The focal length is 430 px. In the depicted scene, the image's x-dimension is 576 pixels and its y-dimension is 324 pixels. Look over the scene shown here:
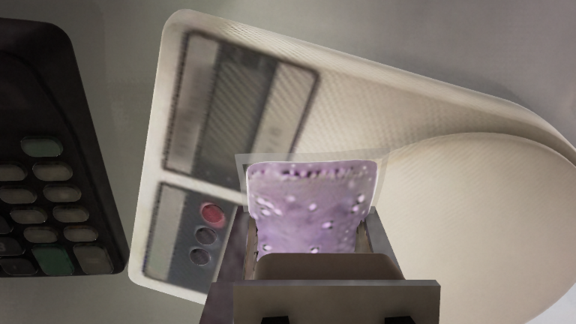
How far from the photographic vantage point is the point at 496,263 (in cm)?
20.9

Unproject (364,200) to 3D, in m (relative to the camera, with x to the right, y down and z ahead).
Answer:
(0.025, 0.012, 0.138)

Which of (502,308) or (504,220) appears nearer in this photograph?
(504,220)

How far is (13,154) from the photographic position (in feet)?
0.625

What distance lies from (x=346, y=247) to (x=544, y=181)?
0.318 feet

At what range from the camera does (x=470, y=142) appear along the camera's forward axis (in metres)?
0.171

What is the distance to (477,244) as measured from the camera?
201 mm

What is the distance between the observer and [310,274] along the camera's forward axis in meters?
0.064

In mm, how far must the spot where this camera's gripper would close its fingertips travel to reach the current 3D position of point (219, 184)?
59

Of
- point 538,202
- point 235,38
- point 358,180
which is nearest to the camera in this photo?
point 358,180

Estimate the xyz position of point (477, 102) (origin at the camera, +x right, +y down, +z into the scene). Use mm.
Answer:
(81, -25, 183)

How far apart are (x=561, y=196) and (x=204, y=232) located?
0.163 metres

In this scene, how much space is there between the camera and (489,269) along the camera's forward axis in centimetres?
21.1

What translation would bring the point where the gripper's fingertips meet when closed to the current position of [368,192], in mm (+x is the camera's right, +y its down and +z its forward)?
(19, -13, -15)

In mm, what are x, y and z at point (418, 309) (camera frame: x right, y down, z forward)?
(17, 19, 56)

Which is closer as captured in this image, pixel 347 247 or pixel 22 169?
pixel 347 247

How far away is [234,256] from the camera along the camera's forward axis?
0.127 metres

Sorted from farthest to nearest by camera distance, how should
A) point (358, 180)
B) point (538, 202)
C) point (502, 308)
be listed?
point (502, 308), point (538, 202), point (358, 180)

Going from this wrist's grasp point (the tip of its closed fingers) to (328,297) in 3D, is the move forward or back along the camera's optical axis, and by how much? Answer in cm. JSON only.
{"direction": "back", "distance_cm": 9.6}

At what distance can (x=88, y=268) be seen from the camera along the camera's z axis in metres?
0.238

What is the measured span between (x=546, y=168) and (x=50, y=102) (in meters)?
0.203

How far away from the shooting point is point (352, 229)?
5.70 inches

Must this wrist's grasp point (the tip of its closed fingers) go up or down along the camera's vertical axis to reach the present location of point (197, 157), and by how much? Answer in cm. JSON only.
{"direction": "up", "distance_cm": 2.5}

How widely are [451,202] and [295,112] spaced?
0.262ft

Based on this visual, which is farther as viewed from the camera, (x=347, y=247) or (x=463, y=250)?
(x=463, y=250)

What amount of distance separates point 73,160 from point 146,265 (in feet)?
0.220

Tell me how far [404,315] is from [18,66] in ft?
0.511
